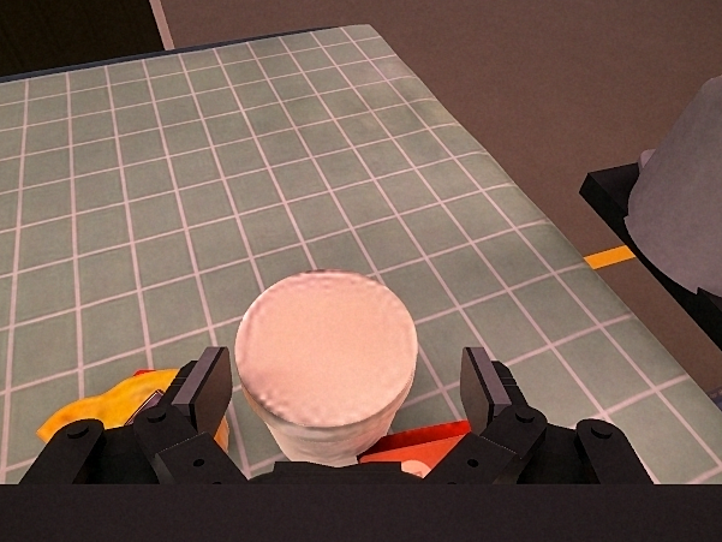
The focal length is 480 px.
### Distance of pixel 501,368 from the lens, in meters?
0.164 m

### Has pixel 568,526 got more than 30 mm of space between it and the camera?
nope

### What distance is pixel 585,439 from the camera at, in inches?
4.8 in

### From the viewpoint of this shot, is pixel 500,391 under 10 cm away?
nope

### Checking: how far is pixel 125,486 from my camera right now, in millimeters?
22 mm

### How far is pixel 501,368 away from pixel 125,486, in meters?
0.155 m

